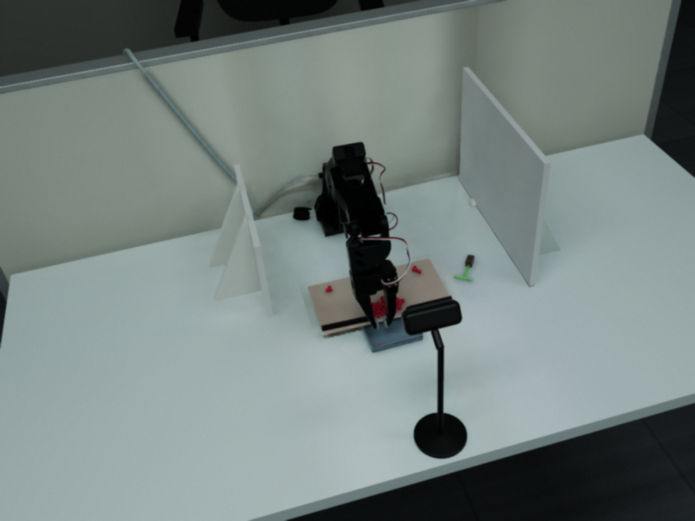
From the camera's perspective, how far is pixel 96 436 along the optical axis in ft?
3.400

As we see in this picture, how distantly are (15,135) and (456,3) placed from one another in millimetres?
774

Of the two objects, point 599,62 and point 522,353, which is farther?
point 599,62

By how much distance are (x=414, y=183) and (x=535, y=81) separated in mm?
305

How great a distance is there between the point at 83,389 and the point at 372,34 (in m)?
0.749

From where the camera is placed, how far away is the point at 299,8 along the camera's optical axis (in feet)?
8.401

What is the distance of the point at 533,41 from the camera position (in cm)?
134.8

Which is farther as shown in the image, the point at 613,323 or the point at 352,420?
the point at 613,323

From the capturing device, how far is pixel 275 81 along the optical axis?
4.149 feet

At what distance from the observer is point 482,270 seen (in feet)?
4.066

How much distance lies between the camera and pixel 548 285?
119.9cm

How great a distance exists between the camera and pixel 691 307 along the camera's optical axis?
1.135 m

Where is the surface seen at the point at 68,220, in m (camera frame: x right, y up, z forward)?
(-0.506, 0.072, 1.327)

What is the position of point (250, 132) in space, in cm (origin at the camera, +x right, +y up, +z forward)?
(-17.4, 23.0, 131.3)

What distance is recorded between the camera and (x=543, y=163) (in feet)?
3.431

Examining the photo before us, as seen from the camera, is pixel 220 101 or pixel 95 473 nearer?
pixel 95 473

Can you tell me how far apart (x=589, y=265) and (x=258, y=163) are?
61.6 cm
